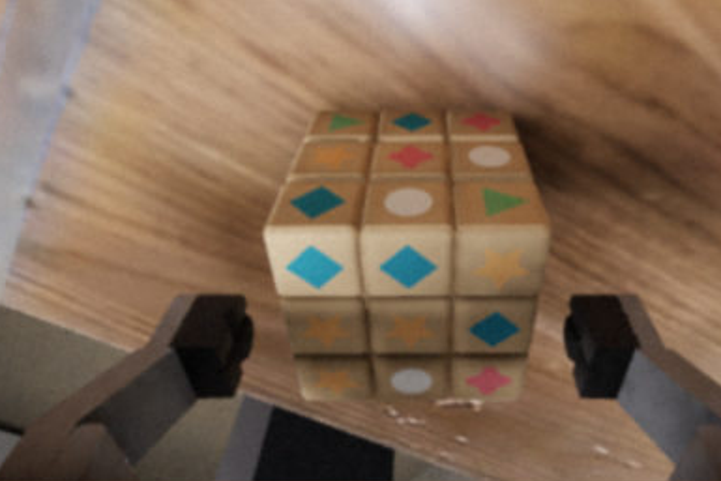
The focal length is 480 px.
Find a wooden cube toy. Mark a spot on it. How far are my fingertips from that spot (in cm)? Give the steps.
Where the fingertips would meet: pixel (408, 308), depth ~ 11.9 cm
Wooden cube toy: pixel (388, 298), depth ~ 10.3 cm
Forward = object depth - fingertip depth = 10.3 - 11.9 = -1.6 cm
Right of the fingertips ~ -0.4 cm
Down from the fingertips ~ -0.6 cm
Distance = sqrt(forward**2 + right**2 + down**2) = sqrt((-1.6)**2 + (-0.4)**2 + (-0.6)**2) = 1.8 cm
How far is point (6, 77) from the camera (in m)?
0.133
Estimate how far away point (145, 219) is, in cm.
16.0
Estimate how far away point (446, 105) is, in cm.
13.8
